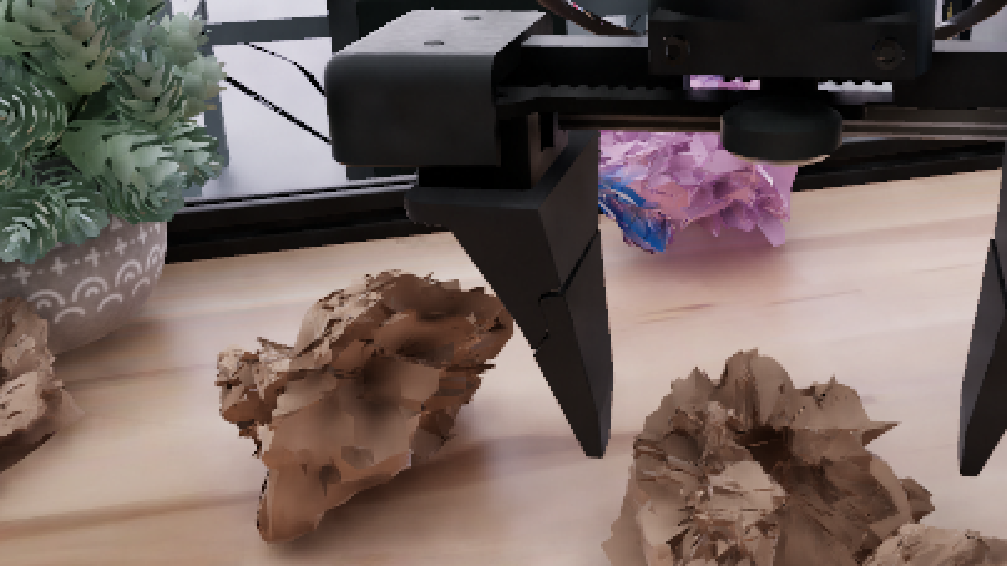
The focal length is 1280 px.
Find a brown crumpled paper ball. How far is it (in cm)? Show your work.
Pixel: (360, 420)
Opposite edges: (319, 299), (408, 468)
Span in pixels = √((408 − 319)² + (468 − 299)²) = 191 px
Actual span ≈ 4.6 cm
Depth = focal length × actual span / span in pixels = 1280 × 4.6 / 191 = 30.8 cm
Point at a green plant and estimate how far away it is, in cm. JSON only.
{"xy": [16, 190], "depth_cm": 36.3}
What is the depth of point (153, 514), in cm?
32.3
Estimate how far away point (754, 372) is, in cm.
30.0
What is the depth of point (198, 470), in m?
0.343
